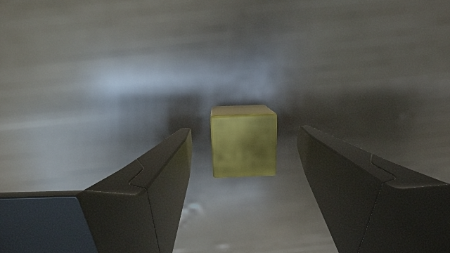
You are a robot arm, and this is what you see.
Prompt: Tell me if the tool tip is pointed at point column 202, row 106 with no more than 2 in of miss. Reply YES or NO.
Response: YES

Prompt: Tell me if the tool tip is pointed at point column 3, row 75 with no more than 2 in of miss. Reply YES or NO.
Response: NO

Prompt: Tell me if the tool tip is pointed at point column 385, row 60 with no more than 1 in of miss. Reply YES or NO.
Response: NO

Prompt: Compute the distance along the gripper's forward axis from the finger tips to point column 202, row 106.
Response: 0.8 in

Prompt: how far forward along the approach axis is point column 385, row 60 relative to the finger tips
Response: 1.0 in

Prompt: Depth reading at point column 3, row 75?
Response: 4.7 in

